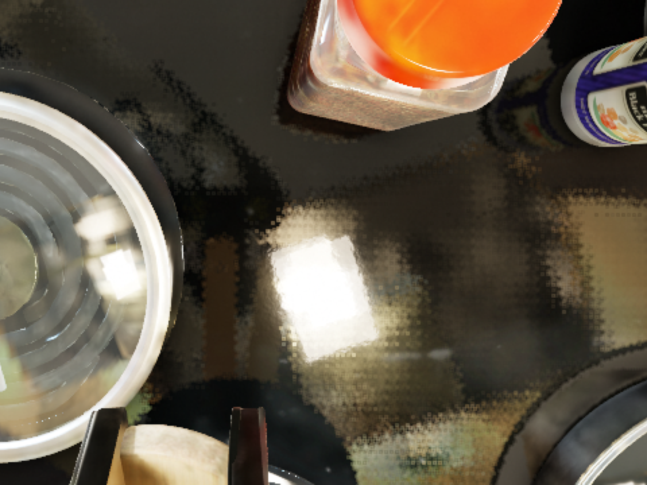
Q: How far do the arm's fingertips sit from the glass lid at x=33, y=271?
A: About 6.6 inches.
